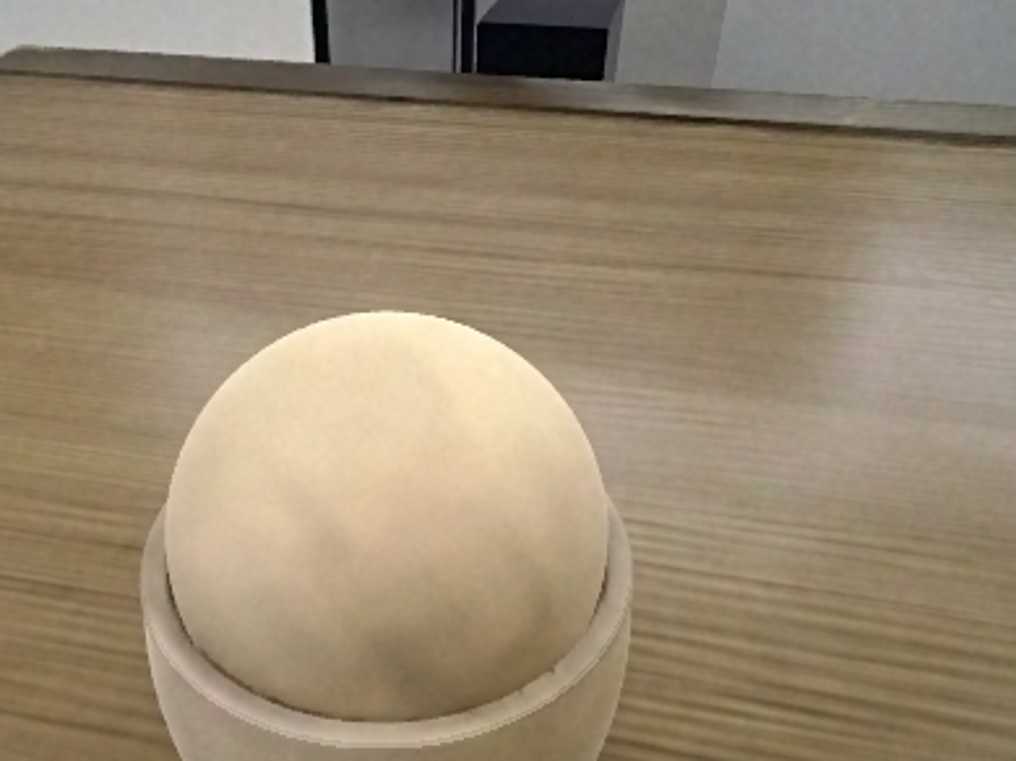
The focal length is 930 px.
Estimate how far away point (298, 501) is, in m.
0.070
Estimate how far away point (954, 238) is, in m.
0.271
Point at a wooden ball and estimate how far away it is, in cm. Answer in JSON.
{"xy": [438, 467], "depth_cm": 7.0}
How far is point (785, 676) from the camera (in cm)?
14.9
